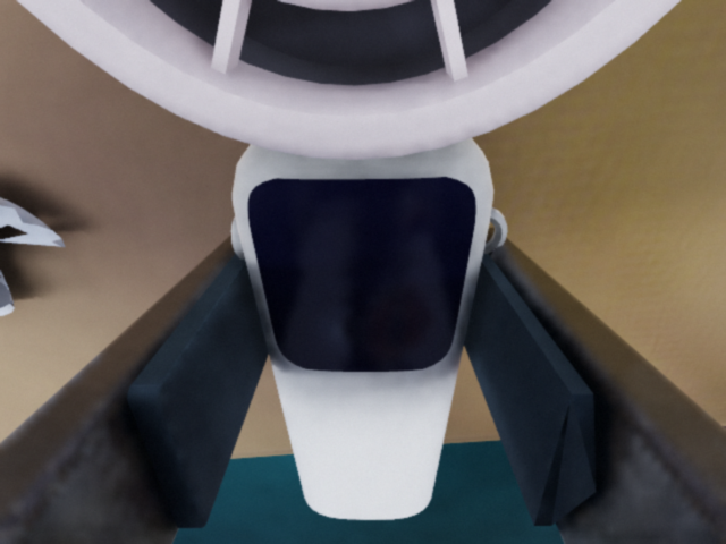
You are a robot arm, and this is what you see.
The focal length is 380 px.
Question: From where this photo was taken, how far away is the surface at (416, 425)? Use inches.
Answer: 3.0 in

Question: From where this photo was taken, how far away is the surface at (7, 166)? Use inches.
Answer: 5.1 in

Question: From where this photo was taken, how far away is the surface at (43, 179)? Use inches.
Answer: 5.2 in

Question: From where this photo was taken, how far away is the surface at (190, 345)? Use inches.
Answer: 1.7 in

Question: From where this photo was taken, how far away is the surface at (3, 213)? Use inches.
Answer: 5.0 in

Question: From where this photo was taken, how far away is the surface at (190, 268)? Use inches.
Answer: 5.9 in

